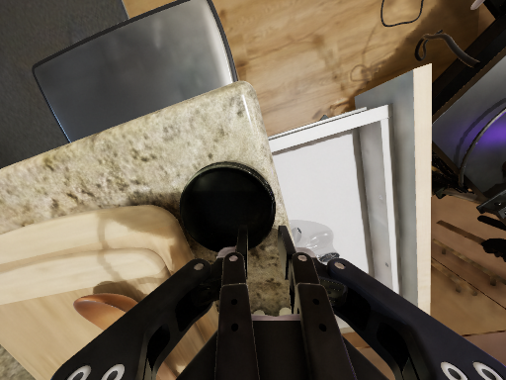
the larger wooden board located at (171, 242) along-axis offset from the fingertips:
3.8 cm
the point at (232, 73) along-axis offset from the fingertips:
26.3 cm
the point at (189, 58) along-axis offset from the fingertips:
26.1 cm
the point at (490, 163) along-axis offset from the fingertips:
14.7 cm
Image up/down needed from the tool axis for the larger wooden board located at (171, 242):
down
